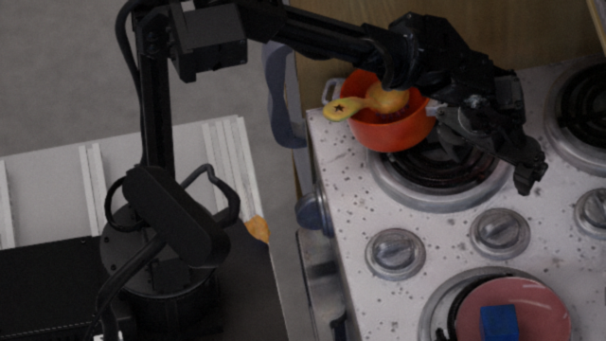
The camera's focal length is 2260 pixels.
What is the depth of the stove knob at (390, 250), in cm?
199.1
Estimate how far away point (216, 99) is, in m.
2.886
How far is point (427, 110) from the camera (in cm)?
202.6
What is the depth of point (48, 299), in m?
1.850
